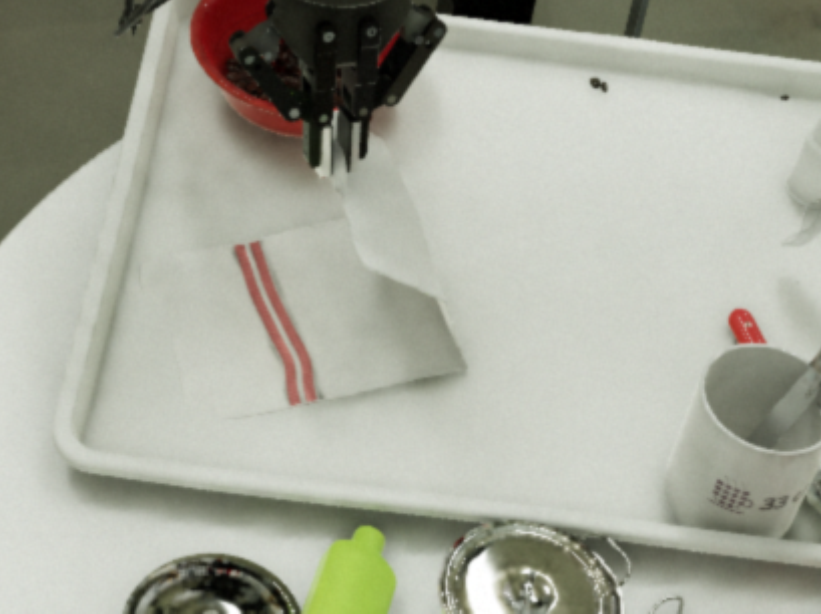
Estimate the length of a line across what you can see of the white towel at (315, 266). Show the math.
True size ~ 17.4 cm
Edges: (170, 314), (423, 232)
Size in the image = sqrt((423 - 170)**2 + (314 - 232)**2) = 266 px
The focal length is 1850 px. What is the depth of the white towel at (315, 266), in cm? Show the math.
Distance from the camera = focal length * true size / size in the image = 1850 * 17.4 / 266 = 121.0 cm
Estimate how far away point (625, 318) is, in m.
1.212
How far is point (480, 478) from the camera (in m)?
1.112
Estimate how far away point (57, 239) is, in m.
1.224
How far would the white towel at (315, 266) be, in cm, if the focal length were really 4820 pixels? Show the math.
Distance from the camera = focal length * true size / size in the image = 4820 * 17.4 / 266 = 315.3 cm
